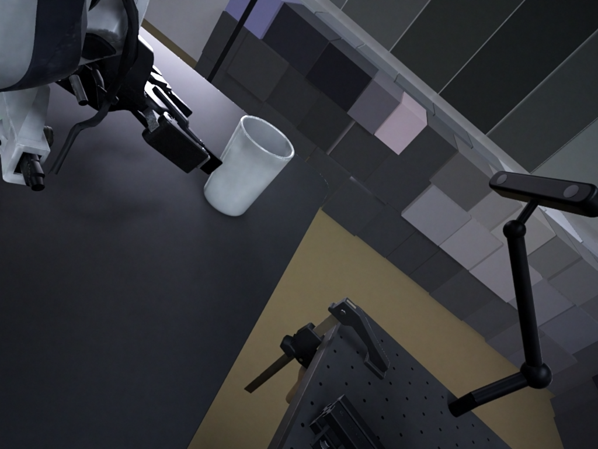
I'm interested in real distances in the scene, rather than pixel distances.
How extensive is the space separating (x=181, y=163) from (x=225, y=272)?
0.571 feet

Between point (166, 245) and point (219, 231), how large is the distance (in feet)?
0.29

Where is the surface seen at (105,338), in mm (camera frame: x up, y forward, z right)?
(-101, 353, -172)

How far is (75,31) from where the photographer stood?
0.16 m

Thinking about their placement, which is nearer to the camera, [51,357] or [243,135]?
[51,357]

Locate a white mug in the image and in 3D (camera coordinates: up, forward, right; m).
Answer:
[235,194], at (0.041, 0.548, -0.088)

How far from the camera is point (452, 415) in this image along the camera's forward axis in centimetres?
58.3

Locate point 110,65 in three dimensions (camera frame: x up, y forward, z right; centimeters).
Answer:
(12.3, 30.7, -14.6)

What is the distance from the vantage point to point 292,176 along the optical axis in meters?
0.78

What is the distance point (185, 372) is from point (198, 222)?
0.693 feet

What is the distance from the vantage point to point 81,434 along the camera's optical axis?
0.29m

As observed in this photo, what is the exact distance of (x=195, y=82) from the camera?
2.651 feet

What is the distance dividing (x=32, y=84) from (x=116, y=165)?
34.6cm

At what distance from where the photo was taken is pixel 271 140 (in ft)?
1.89

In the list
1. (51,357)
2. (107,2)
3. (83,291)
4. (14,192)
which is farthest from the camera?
(14,192)

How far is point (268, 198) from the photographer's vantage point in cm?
67.5

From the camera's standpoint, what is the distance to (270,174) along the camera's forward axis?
1.751 feet
